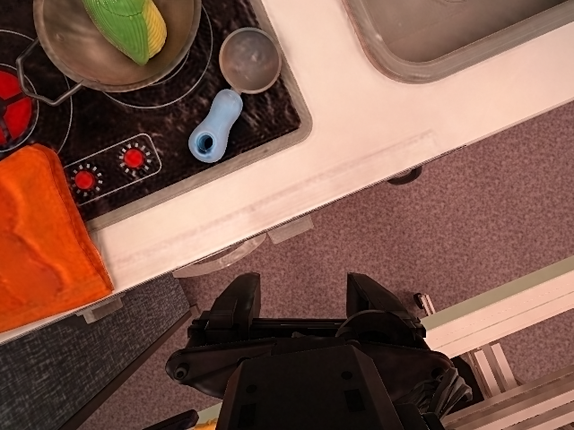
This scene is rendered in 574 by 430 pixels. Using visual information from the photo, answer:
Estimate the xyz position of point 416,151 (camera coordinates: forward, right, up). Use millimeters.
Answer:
(205, 88, 43)

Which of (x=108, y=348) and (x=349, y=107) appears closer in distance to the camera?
(x=349, y=107)

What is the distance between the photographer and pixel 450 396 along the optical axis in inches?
2.50

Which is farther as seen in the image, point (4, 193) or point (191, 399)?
point (191, 399)

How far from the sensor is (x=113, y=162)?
0.206 metres

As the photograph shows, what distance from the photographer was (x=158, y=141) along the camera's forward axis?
8.08 inches

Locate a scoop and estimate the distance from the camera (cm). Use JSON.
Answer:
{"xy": [257, 70], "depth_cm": 20.1}

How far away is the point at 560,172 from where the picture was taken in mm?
828

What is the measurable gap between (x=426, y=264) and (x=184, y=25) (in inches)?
32.51

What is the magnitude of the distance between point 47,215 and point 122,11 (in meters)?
0.135

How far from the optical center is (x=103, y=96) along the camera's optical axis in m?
0.206

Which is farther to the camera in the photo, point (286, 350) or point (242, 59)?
point (242, 59)

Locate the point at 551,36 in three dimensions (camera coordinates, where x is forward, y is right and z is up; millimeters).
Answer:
(202, 176, 119)

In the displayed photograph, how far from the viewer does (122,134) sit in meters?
0.206

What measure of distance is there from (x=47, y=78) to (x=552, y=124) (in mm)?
1093

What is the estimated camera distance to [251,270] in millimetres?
851

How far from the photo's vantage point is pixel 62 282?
205 millimetres

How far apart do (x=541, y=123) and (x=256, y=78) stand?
0.965m
